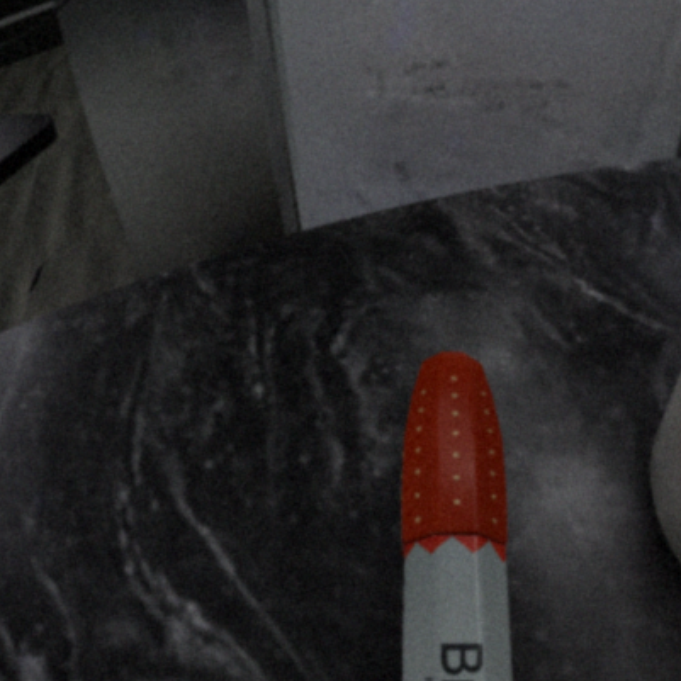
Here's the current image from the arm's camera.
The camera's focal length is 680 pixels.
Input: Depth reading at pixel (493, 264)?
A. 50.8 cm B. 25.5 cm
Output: B
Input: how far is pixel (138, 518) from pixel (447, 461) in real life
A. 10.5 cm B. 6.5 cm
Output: A
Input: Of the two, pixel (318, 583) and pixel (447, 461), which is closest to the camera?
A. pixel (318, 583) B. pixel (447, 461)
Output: B
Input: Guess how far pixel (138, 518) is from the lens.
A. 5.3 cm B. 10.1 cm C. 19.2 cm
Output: C
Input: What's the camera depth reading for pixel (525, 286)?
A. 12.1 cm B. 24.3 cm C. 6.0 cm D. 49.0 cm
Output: B
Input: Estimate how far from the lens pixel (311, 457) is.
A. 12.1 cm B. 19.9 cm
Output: B
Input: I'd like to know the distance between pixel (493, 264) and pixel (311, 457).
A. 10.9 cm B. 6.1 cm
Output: A
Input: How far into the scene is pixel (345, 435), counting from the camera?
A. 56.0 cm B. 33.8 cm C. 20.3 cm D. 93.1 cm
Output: C
